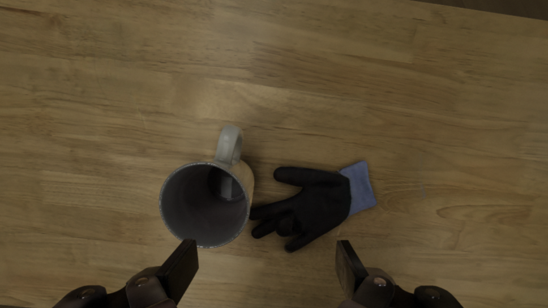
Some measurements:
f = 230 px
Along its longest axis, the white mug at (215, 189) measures 12.0 cm.
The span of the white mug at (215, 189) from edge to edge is 7.6 cm.
